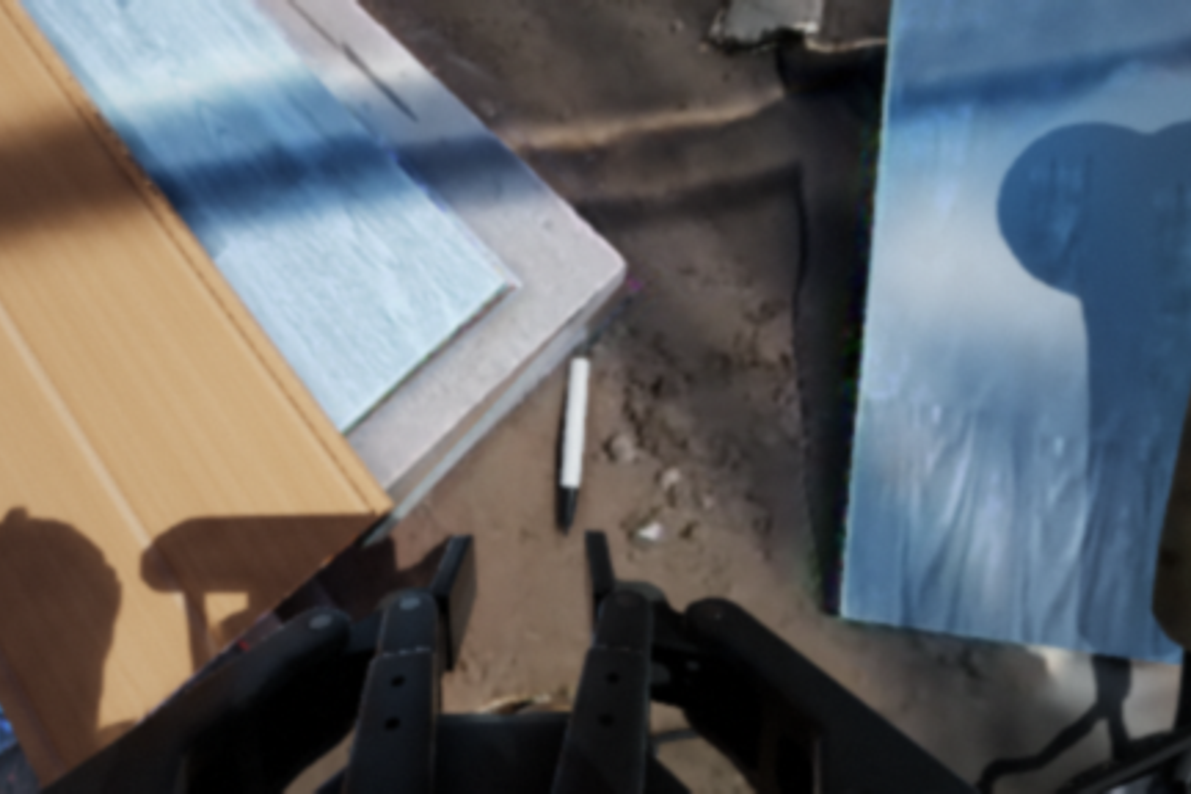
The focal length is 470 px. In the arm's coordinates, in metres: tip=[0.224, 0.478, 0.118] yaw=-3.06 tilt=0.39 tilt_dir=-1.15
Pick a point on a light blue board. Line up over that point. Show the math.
Light blue board: pixel (307, 252)
Going straight down, the gripper lands at: (574, 529)
Gap right in the image ≈ -0.124 m
Gap up in the image ≈ 0.148 m
Image right, in the arm's axes = (cos(yaw), sin(yaw)) = (cos(-3.06), sin(-3.06)) = (-0.997, -0.082)
Image up, in the arm's axes = (-sin(yaw), cos(yaw)) = (0.082, -0.997)
Move = gap right × image right + gap up × image up = -0.124 × (-0.997, -0.082) + 0.148 × (0.082, -0.997) = (0.136, -0.137) m
Target = tip + move = (0.224, 0.478) + (0.136, -0.137) = (0.360, 0.341) m
Distance to move = √(0.136² + (-0.137)²) = 0.193 m
Lined up already (within 0.02 m)? 0.193 ≥ 0.02, so no
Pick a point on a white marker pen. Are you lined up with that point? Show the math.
White marker pen: pixel (572, 486)
Going straight down, the gripper lands at: (574, 529)
Gap right in the image ≈ 0.001 m
Gap up in the image ≈ 0.026 m
Image right, in the arm's axes = (cos(yaw), sin(yaw)) = (cos(-3.06), sin(-3.06)) = (-0.997, -0.082)
Image up, in the arm's axes = (-sin(yaw), cos(yaw)) = (0.082, -0.997)
Move = gap right × image right + gap up × image up = 0.001 × (-0.997, -0.082) + 0.026 × (0.082, -0.997) = (0.001, -0.026) m
Target = tip + move = (0.224, 0.478) + (0.001, -0.026) = (0.225, 0.452) m
Distance to move = √(0.001² + (-0.026)²) = 0.026 m
Lined up (within 0.02 m)? 0.026 ≥ 0.02, so no
